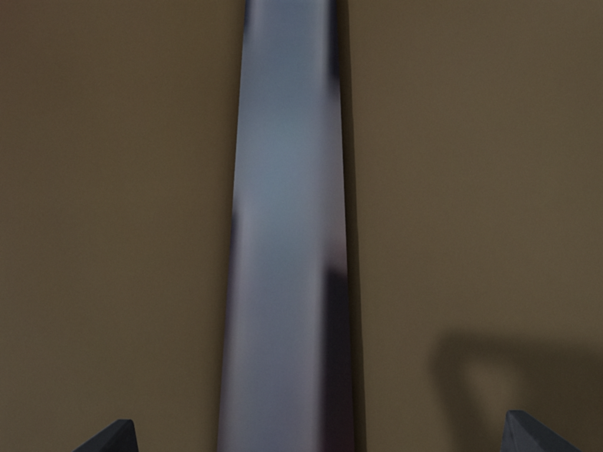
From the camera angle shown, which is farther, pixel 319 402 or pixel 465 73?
pixel 465 73

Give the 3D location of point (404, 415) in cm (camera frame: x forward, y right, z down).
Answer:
(20.8, 3.8, 6.9)

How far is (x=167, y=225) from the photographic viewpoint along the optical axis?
0.754 ft

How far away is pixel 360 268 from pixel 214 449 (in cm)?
8.7

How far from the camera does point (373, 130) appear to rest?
0.236 m

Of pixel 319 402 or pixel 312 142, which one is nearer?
pixel 319 402

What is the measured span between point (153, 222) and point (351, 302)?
8.6cm

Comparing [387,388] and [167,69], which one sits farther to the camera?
[167,69]

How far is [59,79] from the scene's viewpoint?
24.8cm

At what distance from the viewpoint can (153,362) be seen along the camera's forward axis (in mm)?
216

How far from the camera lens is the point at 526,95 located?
23.7 centimetres

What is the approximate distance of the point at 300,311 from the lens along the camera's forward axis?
212 mm

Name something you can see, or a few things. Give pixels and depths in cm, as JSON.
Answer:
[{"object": "gray metal strip", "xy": [276, 142], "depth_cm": 22.9}]

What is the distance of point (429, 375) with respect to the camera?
0.692ft

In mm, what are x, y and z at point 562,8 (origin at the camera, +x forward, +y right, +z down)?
(247, 114, -95)

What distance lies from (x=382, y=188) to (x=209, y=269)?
0.077m

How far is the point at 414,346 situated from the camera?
214 mm

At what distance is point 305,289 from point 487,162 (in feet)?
0.298
